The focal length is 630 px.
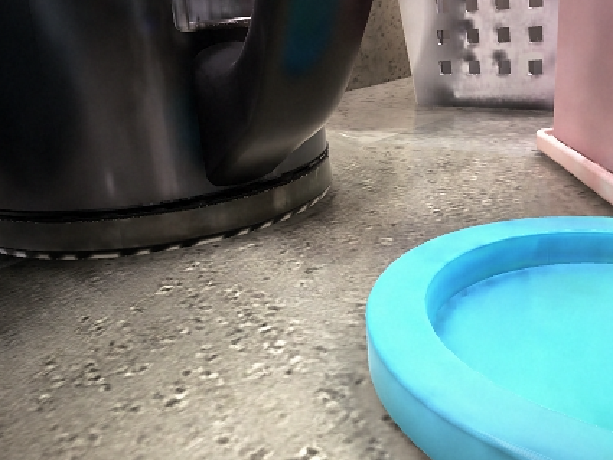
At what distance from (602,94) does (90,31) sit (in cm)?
17.8

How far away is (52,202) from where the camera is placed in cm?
21.0

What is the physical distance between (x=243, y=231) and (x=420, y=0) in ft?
0.908

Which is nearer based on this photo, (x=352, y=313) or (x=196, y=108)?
(x=352, y=313)

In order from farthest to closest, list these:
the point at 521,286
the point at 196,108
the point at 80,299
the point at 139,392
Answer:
the point at 196,108, the point at 80,299, the point at 521,286, the point at 139,392

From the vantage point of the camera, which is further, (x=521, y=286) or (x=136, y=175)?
(x=136, y=175)

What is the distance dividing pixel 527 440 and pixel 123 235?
153 millimetres

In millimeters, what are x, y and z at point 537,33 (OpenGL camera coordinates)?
(158, 134, -429)

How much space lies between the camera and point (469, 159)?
302 millimetres

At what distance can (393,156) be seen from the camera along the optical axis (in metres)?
0.320

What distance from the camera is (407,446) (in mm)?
111

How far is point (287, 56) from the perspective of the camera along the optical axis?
16.4 centimetres

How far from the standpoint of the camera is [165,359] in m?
0.148

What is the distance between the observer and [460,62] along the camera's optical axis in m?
0.429

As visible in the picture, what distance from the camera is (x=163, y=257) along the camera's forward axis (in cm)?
21.1

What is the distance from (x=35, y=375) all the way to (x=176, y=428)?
4.4cm

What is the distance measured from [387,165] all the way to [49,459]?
0.717ft

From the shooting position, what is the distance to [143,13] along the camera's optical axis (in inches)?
7.63

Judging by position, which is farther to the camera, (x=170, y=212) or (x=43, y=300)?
(x=170, y=212)

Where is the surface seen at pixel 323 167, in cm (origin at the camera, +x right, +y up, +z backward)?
(0.7, 2.5, -25.9)

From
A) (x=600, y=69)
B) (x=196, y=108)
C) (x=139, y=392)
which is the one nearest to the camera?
(x=139, y=392)

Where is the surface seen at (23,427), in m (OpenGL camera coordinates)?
(-0.056, -0.039, -0.128)

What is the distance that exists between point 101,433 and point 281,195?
0.124m
